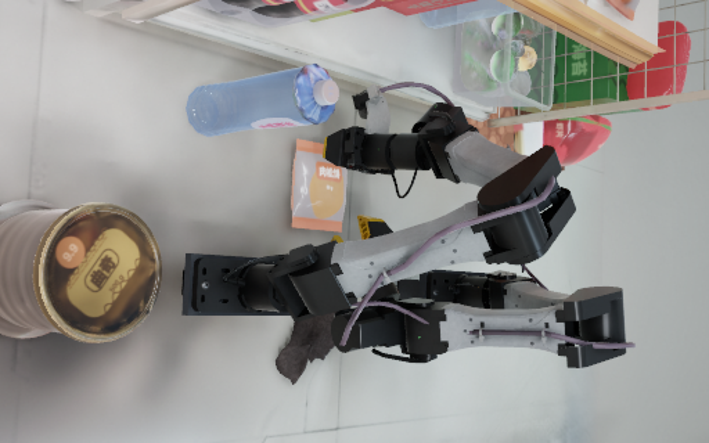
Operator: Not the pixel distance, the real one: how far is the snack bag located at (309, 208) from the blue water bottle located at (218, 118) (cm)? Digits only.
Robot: 25.4
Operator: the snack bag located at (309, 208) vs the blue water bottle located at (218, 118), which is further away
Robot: snack bag
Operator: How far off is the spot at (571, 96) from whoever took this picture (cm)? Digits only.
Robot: 160.0
